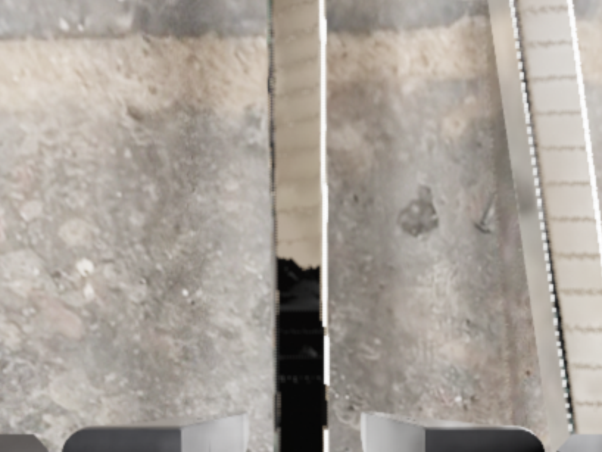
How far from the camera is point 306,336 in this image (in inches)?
6.83

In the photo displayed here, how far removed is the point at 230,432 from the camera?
5.89 inches

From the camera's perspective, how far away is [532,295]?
0.186 meters

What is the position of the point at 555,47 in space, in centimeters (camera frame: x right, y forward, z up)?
(9.0, 16.6, 6.2)

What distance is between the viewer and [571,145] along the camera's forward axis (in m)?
0.167

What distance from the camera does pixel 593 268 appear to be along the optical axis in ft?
0.551

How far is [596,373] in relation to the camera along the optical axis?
169mm

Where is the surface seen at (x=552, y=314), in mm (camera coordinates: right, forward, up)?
(93, 171, -33)

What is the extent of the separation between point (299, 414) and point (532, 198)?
0.390 ft

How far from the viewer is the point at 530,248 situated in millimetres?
181

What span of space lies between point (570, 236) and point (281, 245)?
10.4 centimetres

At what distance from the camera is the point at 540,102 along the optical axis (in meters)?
0.167

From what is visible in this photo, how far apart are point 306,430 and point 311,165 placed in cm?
10.0
